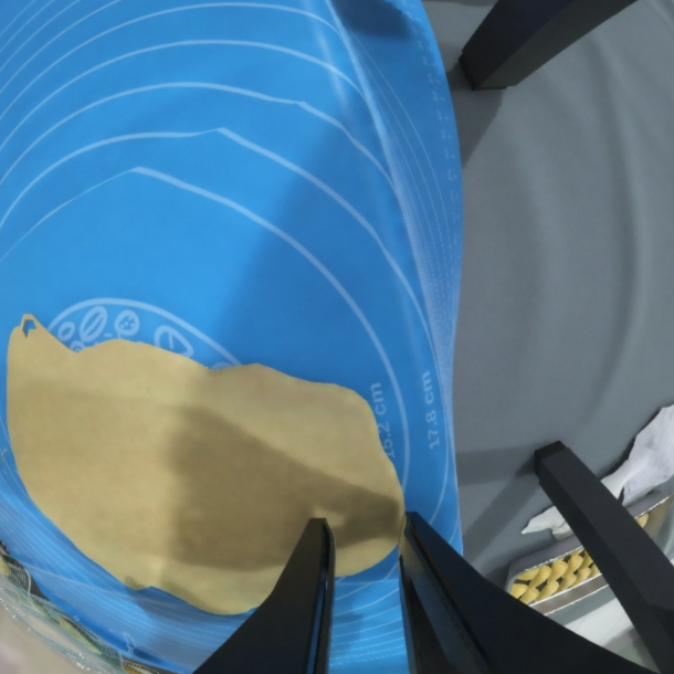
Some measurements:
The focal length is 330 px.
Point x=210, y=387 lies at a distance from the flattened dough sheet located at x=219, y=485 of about 3.0 centimetres.
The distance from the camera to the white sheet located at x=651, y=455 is 32.2 centimetres.
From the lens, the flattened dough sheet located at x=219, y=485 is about 8.0 centimetres away.
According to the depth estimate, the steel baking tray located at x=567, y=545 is 37.1 centimetres from the camera.
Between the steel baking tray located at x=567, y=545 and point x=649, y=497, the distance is 20.4 centimetres.
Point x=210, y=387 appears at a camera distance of 7.2 centimetres.
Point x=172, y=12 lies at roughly 4.6 centimetres from the camera.
